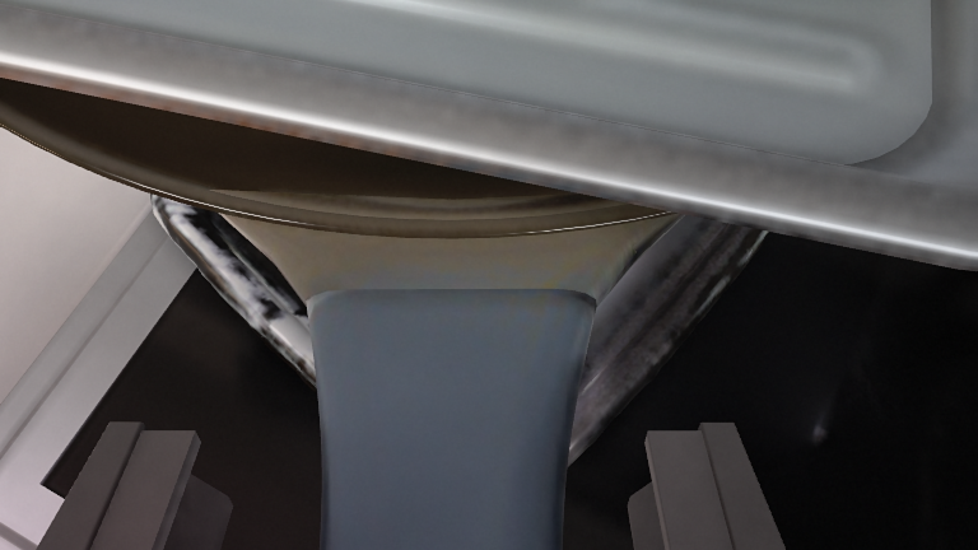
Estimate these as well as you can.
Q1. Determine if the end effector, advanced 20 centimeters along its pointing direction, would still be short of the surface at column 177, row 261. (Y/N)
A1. N.

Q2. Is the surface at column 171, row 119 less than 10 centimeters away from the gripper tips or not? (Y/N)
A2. N.

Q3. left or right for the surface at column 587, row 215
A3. Going by the photo, right.

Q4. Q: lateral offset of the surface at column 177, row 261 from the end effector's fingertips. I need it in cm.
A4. I'd say 12.8 centimeters to the left.

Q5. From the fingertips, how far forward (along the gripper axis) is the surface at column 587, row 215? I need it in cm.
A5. About 3.9 centimeters.

